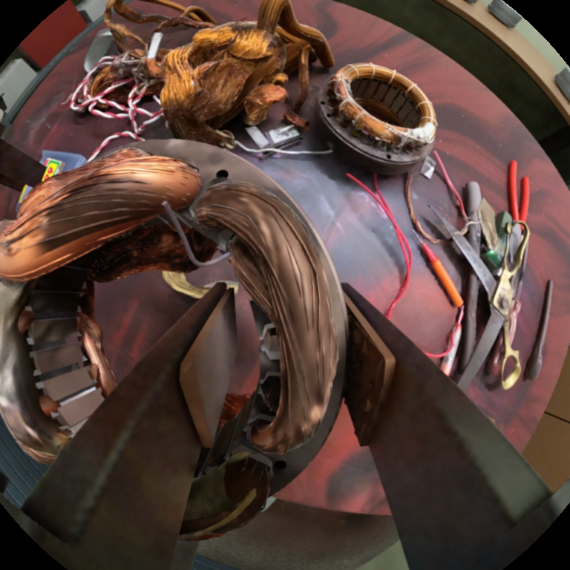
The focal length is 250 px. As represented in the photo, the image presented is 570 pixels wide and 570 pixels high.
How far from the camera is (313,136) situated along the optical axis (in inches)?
8.37

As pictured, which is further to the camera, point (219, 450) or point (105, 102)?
point (105, 102)

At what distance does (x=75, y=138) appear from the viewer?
0.204m

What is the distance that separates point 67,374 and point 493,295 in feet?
1.067

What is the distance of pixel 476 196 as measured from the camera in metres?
0.199

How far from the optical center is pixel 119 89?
19.2cm

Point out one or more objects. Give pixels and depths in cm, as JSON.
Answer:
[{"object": "red white twisted cord", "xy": [154, 118], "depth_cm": 16.1}, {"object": "scissors", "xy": [494, 323], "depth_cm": 18.8}, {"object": "stator", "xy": [415, 125], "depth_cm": 18.2}, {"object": "partly stripped wire", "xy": [450, 239], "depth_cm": 20.9}, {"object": "long rod", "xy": [471, 288], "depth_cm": 19.9}]

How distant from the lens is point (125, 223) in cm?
4.5

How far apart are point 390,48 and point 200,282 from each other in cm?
42.0

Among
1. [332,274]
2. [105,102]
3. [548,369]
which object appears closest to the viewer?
[332,274]

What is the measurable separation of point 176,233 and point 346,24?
434 millimetres

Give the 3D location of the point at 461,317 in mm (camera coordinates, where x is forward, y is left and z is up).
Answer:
(205, -179, -33)

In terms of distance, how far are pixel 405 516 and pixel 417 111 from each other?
27.7 centimetres

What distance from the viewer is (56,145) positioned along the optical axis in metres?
0.203

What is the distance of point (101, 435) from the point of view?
0.064 feet

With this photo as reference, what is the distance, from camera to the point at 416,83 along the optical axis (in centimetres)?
22.1

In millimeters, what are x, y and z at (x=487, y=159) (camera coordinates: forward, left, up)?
(221, -272, 169)
